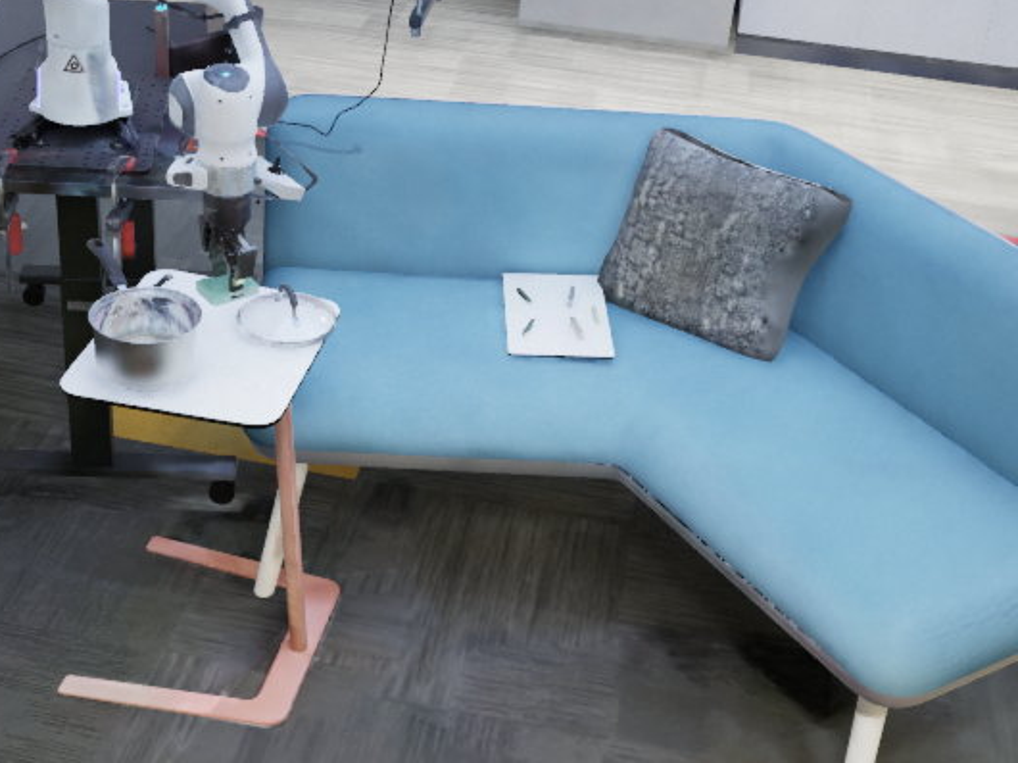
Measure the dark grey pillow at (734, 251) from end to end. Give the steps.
True size ≈ 36.5 cm
Edges: (626, 209), (804, 279)
Apparent size = √((804 − 626)² + (279 − 209)²) = 191 px
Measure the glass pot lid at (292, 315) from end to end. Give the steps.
True size ≈ 16.7 cm
Edges: (236, 315), (336, 315)
Apparent size = 336 − 236 = 100 px
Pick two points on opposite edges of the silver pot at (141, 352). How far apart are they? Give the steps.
True size ≈ 17.5 cm
Edges: (88, 316), (201, 313)
Apparent size = √((201 − 88)² + (316 − 313)²) = 113 px
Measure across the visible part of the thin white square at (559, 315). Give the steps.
True size ≈ 19.5 cm
Edges: (505, 314), (606, 317)
Apparent size = √((606 − 505)² + (317 − 314)²) = 101 px
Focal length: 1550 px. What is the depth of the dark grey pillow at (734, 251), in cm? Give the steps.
Distance from the camera = focal length × true size ÷ apparent size = 1550 × 36.5 ÷ 191 = 296.2 cm
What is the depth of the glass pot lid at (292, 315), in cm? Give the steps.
Distance from the camera = focal length × true size ÷ apparent size = 1550 × 16.7 ÷ 100 = 258.9 cm
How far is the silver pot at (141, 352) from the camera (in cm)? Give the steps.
Distance from the camera = focal length × true size ÷ apparent size = 1550 × 17.5 ÷ 113 = 240.0 cm
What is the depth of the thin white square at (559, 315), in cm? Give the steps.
Distance from the camera = focal length × true size ÷ apparent size = 1550 × 19.5 ÷ 101 = 299.3 cm
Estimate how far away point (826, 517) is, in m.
2.508
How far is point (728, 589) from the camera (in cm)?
304.6
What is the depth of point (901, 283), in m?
2.780
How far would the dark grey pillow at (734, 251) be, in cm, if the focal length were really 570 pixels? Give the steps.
Distance from the camera = focal length × true size ÷ apparent size = 570 × 36.5 ÷ 191 = 108.9 cm
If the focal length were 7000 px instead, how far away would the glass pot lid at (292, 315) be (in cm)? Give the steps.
Distance from the camera = focal length × true size ÷ apparent size = 7000 × 16.7 ÷ 100 = 1169.0 cm
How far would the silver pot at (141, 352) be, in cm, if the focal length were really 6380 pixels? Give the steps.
Distance from the camera = focal length × true size ÷ apparent size = 6380 × 17.5 ÷ 113 = 988.1 cm
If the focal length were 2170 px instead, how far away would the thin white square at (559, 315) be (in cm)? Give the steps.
Distance from the camera = focal length × true size ÷ apparent size = 2170 × 19.5 ÷ 101 = 419.0 cm
